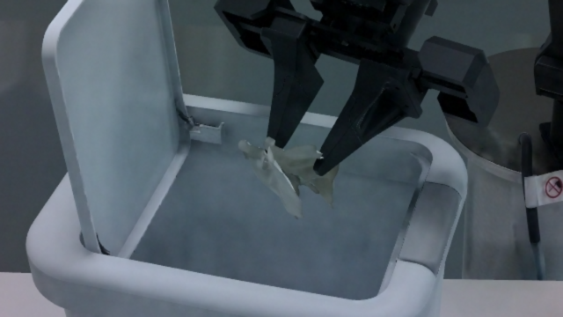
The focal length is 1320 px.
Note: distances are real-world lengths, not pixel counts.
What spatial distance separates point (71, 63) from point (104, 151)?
7.9cm

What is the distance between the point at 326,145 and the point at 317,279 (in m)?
0.225

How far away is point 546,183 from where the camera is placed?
4.461 feet

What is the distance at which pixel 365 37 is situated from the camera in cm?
84.0

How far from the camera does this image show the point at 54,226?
843 mm

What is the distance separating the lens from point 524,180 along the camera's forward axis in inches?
53.83

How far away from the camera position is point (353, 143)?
822mm

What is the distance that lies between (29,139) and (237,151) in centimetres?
182.1

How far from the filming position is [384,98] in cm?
83.2

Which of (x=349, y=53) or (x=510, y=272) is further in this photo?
(x=510, y=272)

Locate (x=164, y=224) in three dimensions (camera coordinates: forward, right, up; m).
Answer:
(1.013, -0.090, -0.051)

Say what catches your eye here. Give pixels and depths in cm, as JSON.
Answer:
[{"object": "crumpled white paper", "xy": [276, 173], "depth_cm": 81.6}]

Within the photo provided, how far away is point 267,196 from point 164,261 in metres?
0.113

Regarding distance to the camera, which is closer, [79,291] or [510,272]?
[79,291]

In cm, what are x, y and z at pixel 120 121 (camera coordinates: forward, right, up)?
(84.8, -10.3, 2.3)

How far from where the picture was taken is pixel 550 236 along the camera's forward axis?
1.457 meters

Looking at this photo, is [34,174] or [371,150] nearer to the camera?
[371,150]

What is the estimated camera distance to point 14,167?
8.647 ft
